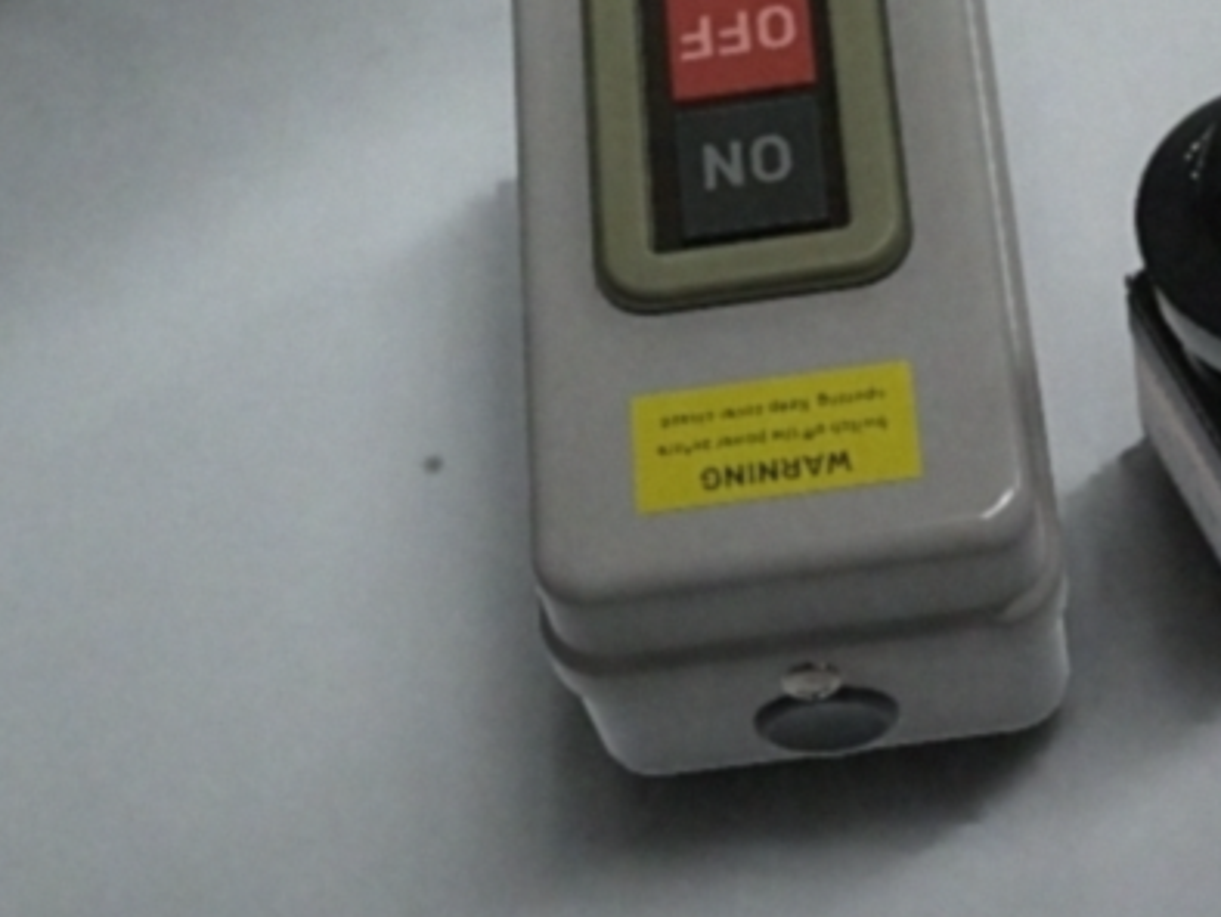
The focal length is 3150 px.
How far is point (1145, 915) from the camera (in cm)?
34.8
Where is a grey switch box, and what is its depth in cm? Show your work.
Location: (776, 317)
Edges: (524, 343), (1022, 273)
Size in pixels = sqrt((1022 - 524)**2 + (343 - 273)**2) = 503 px
Real size ~ 5.6 cm
Distance = focal length * real size / size in pixels = 3150 * 5.6 / 503 = 35.1 cm
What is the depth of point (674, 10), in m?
0.359
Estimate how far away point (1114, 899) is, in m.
0.349
